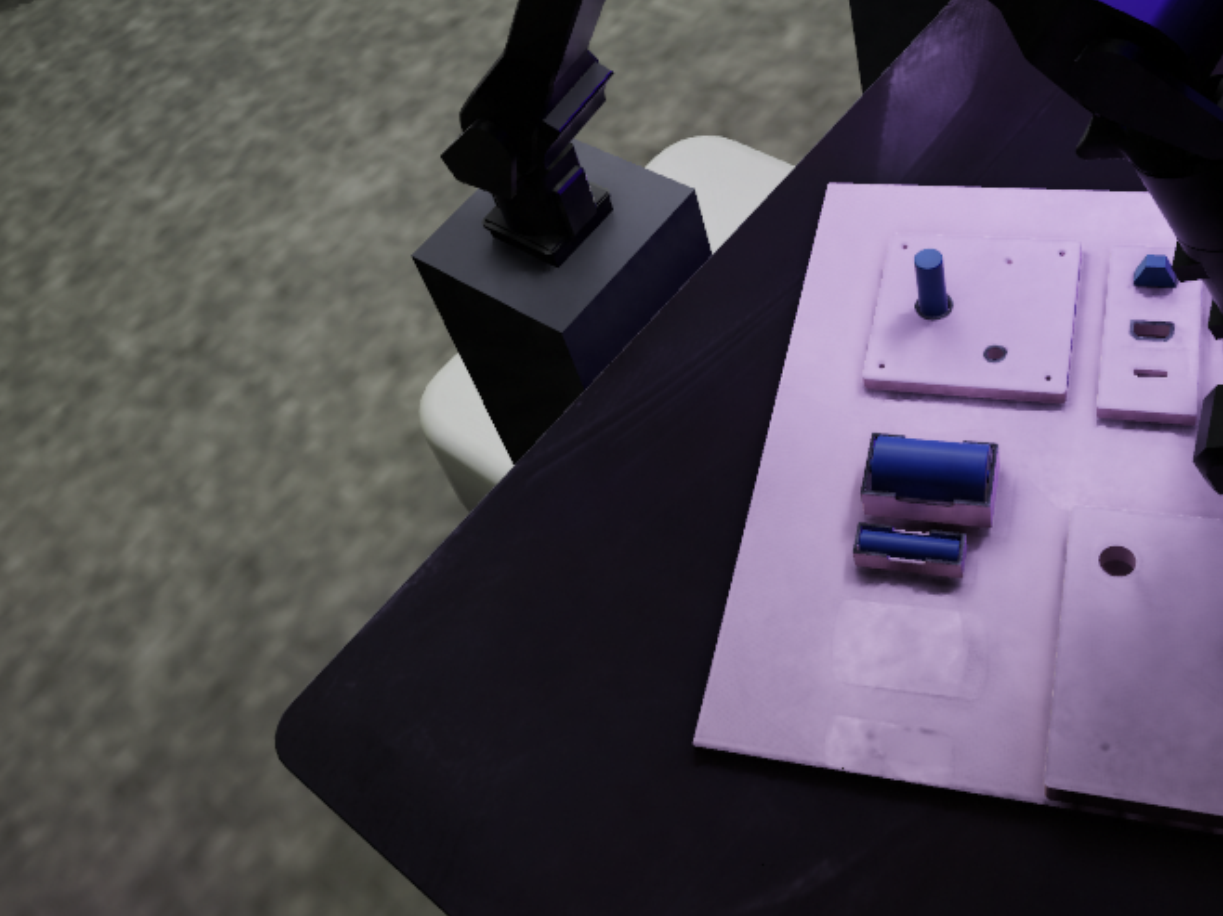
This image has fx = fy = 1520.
[request] Is the blue large cylinder at (917, 458)'s width under 6cm?
A) Yes
B) No
[reply] A
[request] please estimate depth for the blue large cylinder at (917, 458)
A) 124.6cm
B) 78.7cm
[reply] B
[request] What distance is the blue cylinder at (893, 549) from the camera at?
A) 77.9cm
B) 158.0cm
[reply] A
